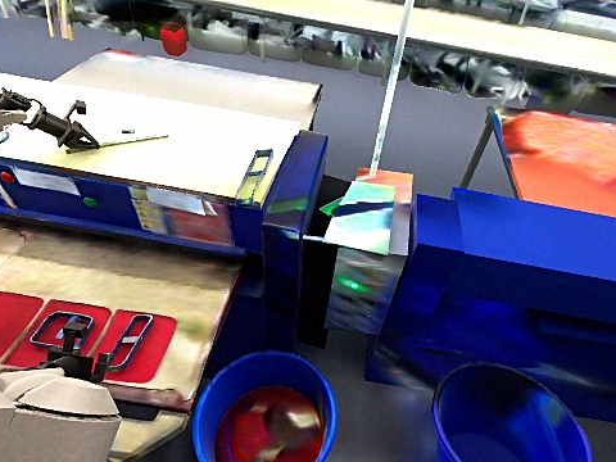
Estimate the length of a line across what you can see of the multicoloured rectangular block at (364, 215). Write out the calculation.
Real size ≈ 18.6 cm
Endpoints: (336, 209), (391, 221)
Size in pixels = sqrt((391 - 336)^2 + (221 - 209)^2) = 56 px
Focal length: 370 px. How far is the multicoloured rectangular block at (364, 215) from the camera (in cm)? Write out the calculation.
Distance from the camera = focal length * real size / size in pixels = 370 * 18.6 / 56 = 122.9 cm
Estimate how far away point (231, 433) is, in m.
1.48
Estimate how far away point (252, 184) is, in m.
1.17
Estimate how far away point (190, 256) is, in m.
1.38
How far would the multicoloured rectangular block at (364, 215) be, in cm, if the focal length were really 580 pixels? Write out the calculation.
Distance from the camera = focal length * real size / size in pixels = 580 * 18.6 / 56 = 192.6 cm
